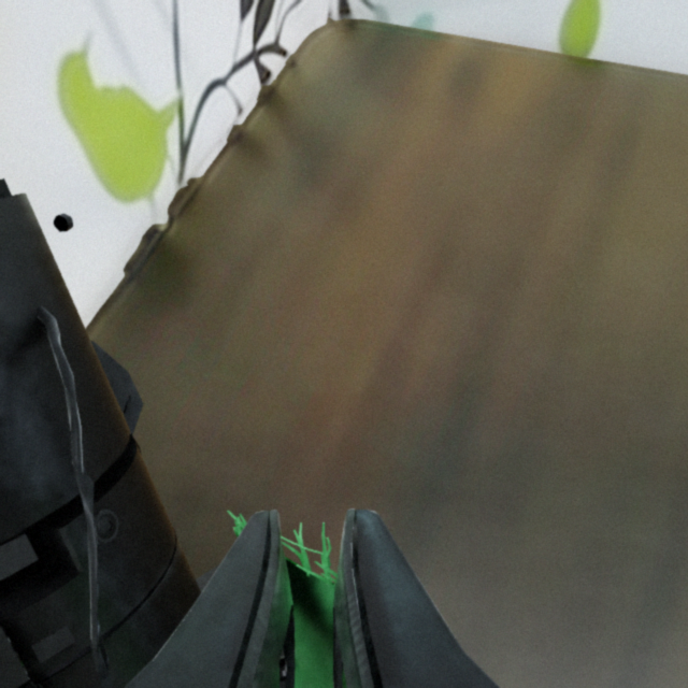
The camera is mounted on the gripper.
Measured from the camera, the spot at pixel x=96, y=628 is 9.2 cm away.
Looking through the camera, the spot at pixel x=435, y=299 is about 33.9 cm away.
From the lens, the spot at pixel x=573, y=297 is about 33.2 cm away.
